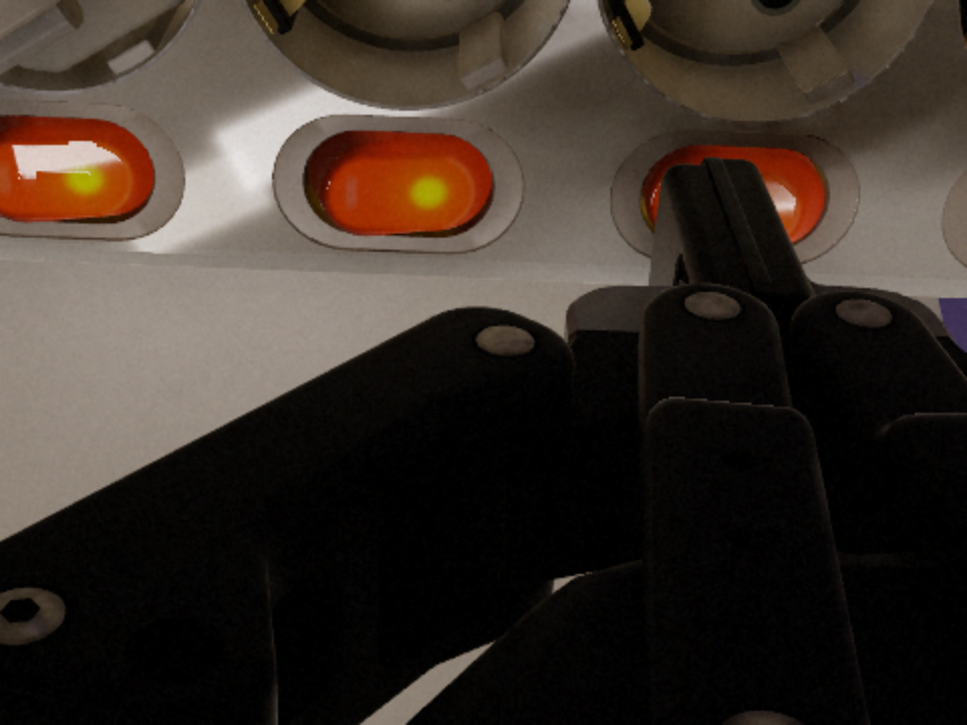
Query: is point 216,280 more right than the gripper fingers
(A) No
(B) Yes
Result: (A) No
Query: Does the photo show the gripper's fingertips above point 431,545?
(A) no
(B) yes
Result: (B) yes
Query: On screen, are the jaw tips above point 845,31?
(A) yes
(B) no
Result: (B) no
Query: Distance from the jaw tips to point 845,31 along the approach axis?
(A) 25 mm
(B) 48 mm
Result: (A) 25 mm
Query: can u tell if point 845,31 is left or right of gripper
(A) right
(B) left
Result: (A) right
